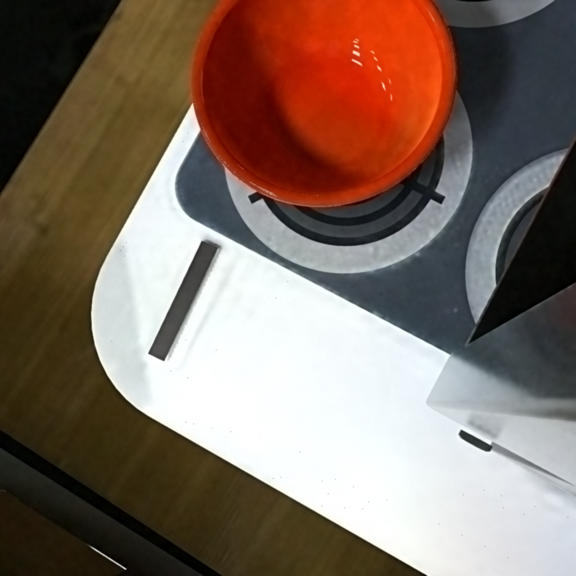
The depth of pixel [171, 345] is 40.2 centimeters.
The camera sees pixel [327, 130] at a depth of 40.7 centimeters.
Comparing pixel [90, 544] with pixel [453, 66], the nearer to the camera is pixel [453, 66].
The straight-line distance between pixel [171, 345] and pixel [327, 130] is 12.4 centimeters.
Looking through the camera, pixel [309, 186] is about 39.1 centimeters away.
The distance from the camera to pixel [336, 88] is 40.9 centimeters.
